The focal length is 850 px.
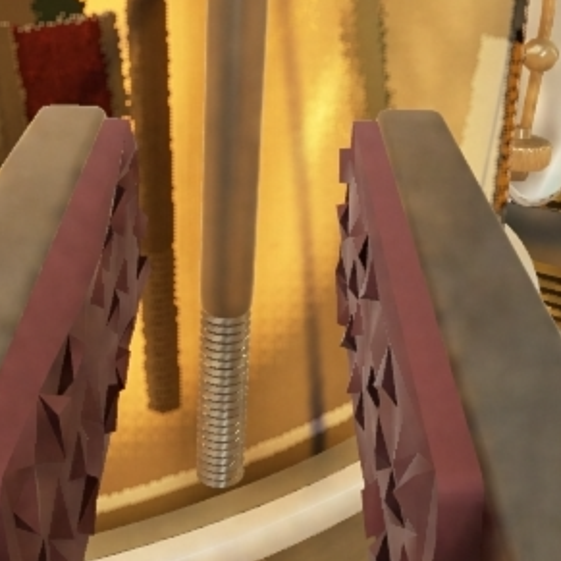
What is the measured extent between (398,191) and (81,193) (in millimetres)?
21

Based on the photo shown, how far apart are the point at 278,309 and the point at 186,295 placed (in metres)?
0.016

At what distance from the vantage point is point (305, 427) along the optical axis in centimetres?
13.7

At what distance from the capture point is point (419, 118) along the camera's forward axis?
6.7cm

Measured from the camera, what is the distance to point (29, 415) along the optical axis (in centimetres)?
4.0

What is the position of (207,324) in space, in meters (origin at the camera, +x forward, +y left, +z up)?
(0.103, 0.009, -0.005)

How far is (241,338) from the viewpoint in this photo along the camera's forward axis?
0.340 ft

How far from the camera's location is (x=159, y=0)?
3.85 inches

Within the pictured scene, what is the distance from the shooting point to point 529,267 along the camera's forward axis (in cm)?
22.4

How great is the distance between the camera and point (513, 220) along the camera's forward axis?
85.7 centimetres

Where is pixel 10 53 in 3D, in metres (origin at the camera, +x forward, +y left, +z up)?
(0.092, 0.030, 0.025)

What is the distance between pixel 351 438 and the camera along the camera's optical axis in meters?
0.146

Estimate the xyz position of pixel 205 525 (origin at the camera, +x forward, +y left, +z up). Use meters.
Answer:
(0.124, 0.011, -0.035)

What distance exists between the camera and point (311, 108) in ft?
0.380
